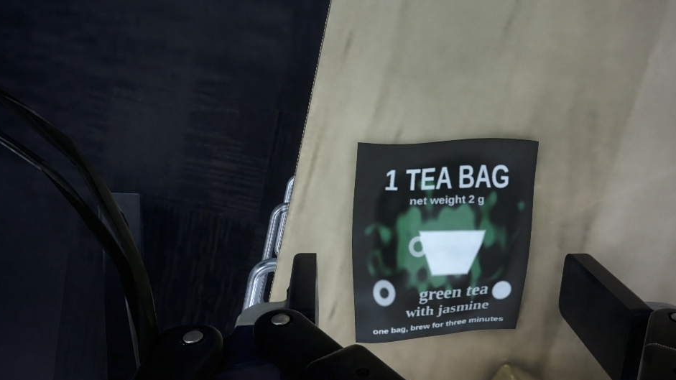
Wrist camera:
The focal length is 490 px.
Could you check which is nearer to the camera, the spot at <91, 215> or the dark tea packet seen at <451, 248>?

the spot at <91, 215>

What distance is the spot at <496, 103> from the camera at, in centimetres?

16.9 centimetres

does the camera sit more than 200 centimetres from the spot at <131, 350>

no

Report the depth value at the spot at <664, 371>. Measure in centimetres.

8.8 centimetres

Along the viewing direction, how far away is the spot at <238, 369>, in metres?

0.106 metres

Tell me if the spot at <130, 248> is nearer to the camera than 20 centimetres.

yes

